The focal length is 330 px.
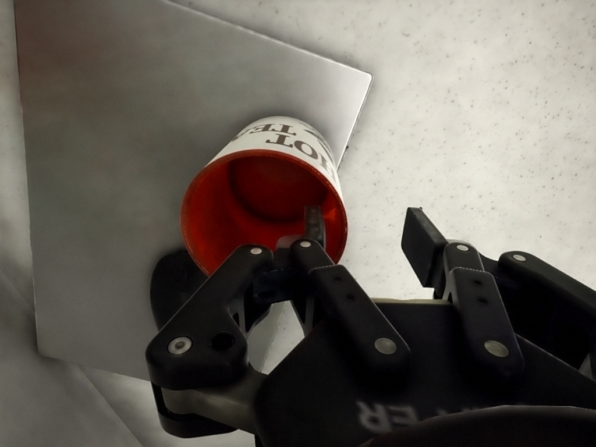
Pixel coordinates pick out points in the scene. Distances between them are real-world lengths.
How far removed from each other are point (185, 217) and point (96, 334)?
0.255m

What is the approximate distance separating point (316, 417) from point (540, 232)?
304mm

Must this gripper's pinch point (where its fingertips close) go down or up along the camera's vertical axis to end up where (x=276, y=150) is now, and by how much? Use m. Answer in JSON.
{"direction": "up", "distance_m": 0.032}

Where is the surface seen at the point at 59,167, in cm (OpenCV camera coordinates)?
(-18.3, -4.3, 25.5)

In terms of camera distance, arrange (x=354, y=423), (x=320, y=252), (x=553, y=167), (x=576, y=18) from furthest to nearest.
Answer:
1. (x=553, y=167)
2. (x=576, y=18)
3. (x=320, y=252)
4. (x=354, y=423)

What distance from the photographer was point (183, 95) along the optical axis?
0.227 m

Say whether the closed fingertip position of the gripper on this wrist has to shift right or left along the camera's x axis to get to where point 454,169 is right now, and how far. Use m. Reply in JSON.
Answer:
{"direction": "right", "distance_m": 0.092}

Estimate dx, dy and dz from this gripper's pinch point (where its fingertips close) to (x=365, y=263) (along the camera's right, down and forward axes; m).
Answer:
(0.030, 0.038, 0.135)

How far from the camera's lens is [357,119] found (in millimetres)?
233

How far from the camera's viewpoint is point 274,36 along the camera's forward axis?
0.746ft

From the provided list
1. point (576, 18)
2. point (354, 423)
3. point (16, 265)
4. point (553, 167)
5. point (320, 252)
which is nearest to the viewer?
point (354, 423)

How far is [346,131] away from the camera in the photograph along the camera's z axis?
233 mm

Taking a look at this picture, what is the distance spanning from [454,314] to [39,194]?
0.308 metres

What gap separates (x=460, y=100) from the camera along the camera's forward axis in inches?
9.51

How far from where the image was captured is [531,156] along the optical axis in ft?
0.846

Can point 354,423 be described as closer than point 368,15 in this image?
Yes

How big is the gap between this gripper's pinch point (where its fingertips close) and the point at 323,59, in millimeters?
114

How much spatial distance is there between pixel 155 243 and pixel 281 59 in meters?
0.179

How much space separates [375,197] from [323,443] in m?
0.233

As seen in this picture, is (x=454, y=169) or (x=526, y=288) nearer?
(x=526, y=288)

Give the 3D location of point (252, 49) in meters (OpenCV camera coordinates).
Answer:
(-0.029, -0.112, 0.212)

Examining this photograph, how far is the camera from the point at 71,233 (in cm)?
28.1

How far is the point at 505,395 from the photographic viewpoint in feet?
0.238

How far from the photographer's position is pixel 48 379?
0.357 meters

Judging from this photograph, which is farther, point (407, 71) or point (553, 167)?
point (553, 167)

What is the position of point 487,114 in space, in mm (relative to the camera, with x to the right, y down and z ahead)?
(140, -80, 245)
